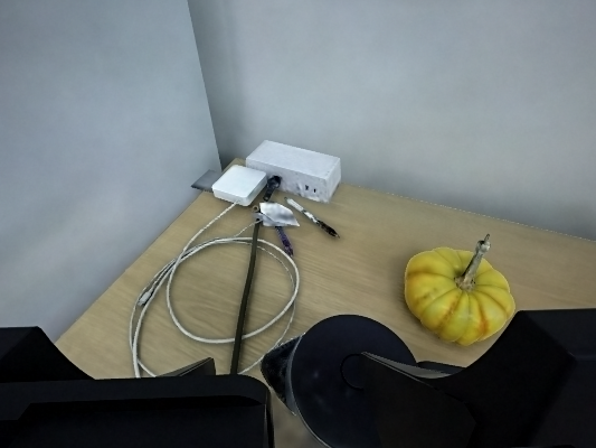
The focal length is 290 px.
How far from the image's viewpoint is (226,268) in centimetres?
45.5

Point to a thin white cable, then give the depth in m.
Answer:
(147, 295), 0.410 m

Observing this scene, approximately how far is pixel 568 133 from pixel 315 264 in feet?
1.574

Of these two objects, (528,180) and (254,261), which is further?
(528,180)

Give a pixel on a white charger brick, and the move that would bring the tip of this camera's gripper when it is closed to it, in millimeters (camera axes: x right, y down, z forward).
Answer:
(237,184), offset (-109, -146, 398)

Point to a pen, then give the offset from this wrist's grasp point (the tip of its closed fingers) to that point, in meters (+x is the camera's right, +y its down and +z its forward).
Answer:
[323, 225], offset (0.050, -0.069, 0.358)

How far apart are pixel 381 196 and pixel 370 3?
0.324 m

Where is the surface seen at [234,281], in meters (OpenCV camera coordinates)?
(-0.096, 0.087, 0.438)

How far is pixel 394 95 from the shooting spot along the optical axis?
55.7 cm

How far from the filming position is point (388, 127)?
1.968 ft

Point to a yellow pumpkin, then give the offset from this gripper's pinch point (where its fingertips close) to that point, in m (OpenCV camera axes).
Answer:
[460,306], offset (0.194, 0.024, 0.192)

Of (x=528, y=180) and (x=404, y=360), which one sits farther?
(x=528, y=180)

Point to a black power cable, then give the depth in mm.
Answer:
(238,334), 367 mm

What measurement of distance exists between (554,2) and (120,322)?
0.733 metres

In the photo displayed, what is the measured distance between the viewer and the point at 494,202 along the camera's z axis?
62.6cm

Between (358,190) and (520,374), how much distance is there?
556mm

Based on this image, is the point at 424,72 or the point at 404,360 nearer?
the point at 404,360

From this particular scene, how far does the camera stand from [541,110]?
49.2 cm

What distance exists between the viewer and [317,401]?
6.37 inches

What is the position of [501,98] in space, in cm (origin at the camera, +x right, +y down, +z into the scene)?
(34.2, -21.2, 50.0)

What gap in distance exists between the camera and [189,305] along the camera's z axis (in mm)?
409

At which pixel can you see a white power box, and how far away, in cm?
(296, 169), 54.5 cm

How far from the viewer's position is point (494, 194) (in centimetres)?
61.5
